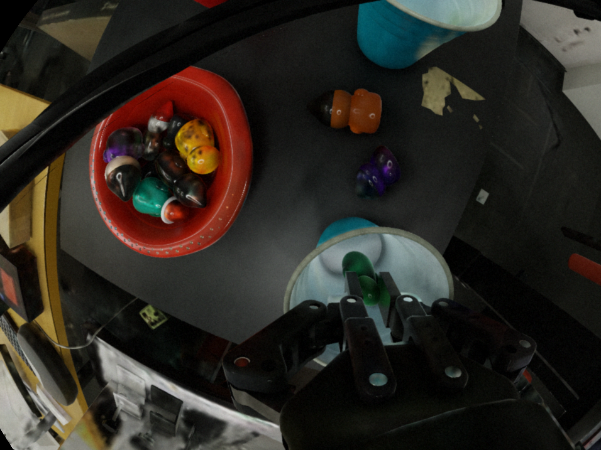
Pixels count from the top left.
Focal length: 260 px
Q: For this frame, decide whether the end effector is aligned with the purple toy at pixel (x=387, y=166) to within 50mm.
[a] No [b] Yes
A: [a]
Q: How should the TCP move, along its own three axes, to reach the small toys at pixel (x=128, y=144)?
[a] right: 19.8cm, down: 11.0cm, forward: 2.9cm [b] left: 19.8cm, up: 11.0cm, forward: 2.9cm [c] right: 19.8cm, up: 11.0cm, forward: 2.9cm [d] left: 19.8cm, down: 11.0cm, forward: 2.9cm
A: [b]
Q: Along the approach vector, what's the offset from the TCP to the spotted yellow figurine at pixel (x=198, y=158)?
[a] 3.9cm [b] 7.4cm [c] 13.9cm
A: [a]
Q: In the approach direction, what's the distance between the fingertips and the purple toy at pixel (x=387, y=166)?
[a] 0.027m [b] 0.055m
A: [b]
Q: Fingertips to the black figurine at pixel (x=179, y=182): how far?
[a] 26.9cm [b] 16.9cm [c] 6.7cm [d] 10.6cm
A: [b]
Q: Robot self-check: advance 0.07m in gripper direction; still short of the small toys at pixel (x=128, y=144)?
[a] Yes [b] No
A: [b]
